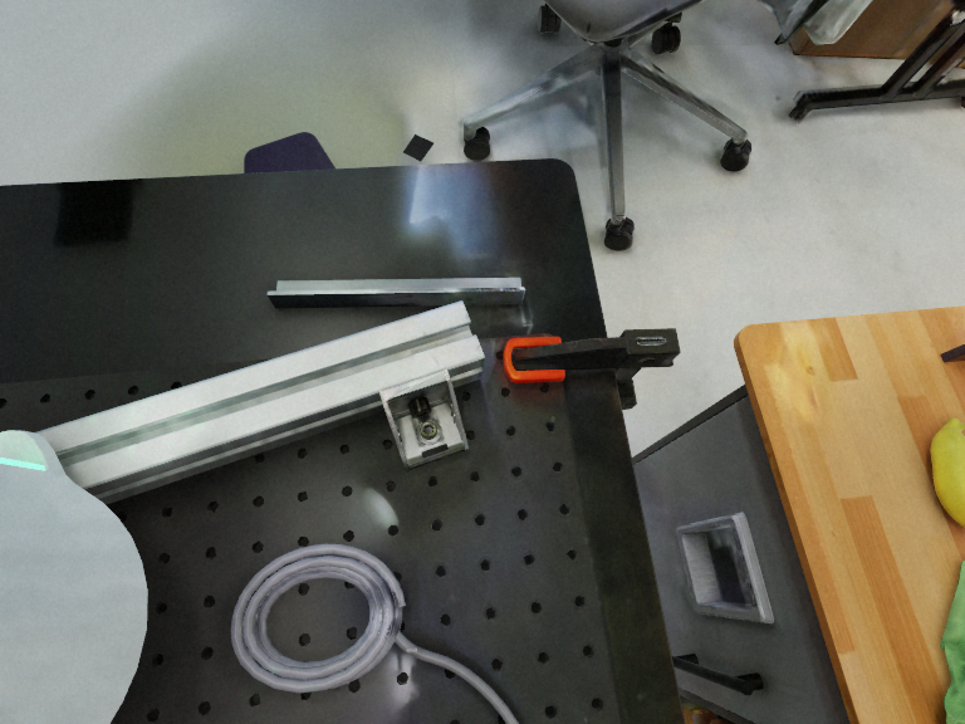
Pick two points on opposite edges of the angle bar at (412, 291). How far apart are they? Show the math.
Real size ≈ 17.0 cm
Endpoints: (266, 294), (525, 290)
Apparent size = sqrt((525 - 266)^2 + (294 - 290)^2) = 259 px
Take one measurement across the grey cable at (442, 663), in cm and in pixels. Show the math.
Real size ≈ 7.2 cm
Endpoints: (398, 632), (512, 713)
Apparent size = sqrt((512 - 398)^2 + (713 - 632)^2) = 140 px
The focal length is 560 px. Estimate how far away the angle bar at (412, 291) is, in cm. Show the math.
Distance = focal length * real size / apparent size = 560 * 17.0 / 259 = 36.8 cm
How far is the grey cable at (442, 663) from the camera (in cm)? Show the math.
Distance = focal length * real size / apparent size = 560 * 7.2 / 140 = 28.8 cm
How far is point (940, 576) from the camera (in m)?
0.479
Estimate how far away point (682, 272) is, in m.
1.245
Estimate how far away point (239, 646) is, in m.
0.286
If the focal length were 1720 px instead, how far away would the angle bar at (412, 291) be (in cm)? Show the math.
Distance = focal length * real size / apparent size = 1720 * 17.0 / 259 = 112.9 cm
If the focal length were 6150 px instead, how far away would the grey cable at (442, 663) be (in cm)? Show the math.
Distance = focal length * real size / apparent size = 6150 * 7.2 / 140 = 316.3 cm
